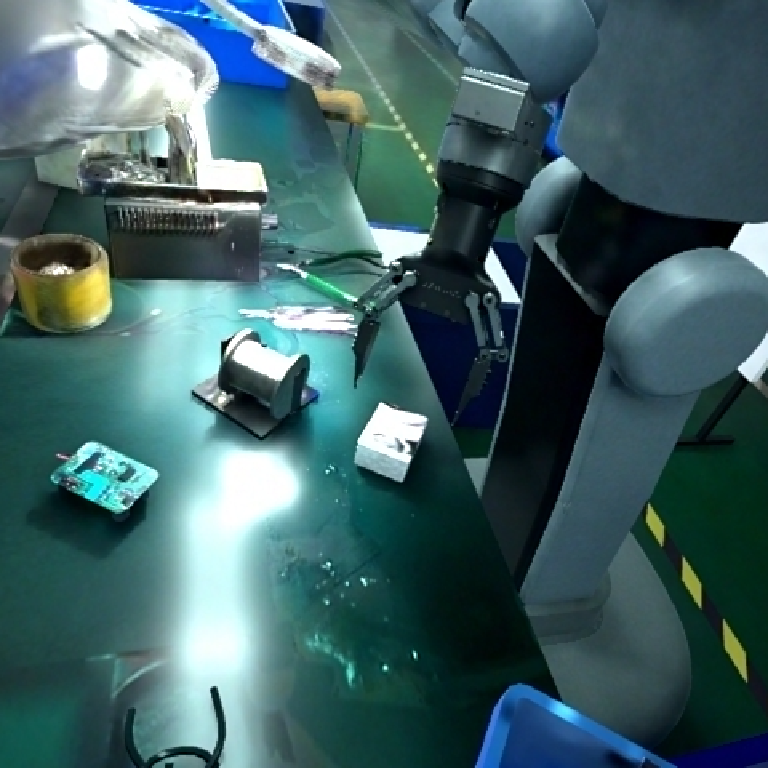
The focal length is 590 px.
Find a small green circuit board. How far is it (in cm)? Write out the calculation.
Position in the image: (111, 484)
Opposite edges: (56, 456), (142, 499)
Size in pixels = sqrt((142 - 56)^2 + (499 - 456)^2) = 96 px
Real size ≈ 6.8 cm
Depth = focal length * real size / size in pixels = 590 * 6.8 / 96 = 41.8 cm
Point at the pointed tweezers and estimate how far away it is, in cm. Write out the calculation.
Position in the image: (296, 317)
Opposite edges: (240, 315), (352, 315)
Size in pixels = 352 - 240 = 112 px
Real size ≈ 12.2 cm
Depth = focal length * real size / size in pixels = 590 * 12.2 / 112 = 64.3 cm
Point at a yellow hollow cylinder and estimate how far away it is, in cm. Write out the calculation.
Position in the image: (80, 300)
Opposite edges: (55, 233), (64, 332)
Size in pixels = sqrt((64 - 55)^2 + (332 - 233)^2) = 99 px
Real size ≈ 9.7 cm
Depth = focal length * real size / size in pixels = 590 * 9.7 / 99 = 57.8 cm
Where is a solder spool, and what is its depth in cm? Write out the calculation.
Position in the image: (264, 386)
Opposite edges: (233, 423), (280, 353)
Size in pixels = sqrt((280 - 233)^2 + (423 - 353)^2) = 84 px
Real size ≈ 7.3 cm
Depth = focal length * real size / size in pixels = 590 * 7.3 / 84 = 51.3 cm
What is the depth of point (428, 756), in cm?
34.3
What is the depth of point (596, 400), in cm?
59.0
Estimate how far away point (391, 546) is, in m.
0.447
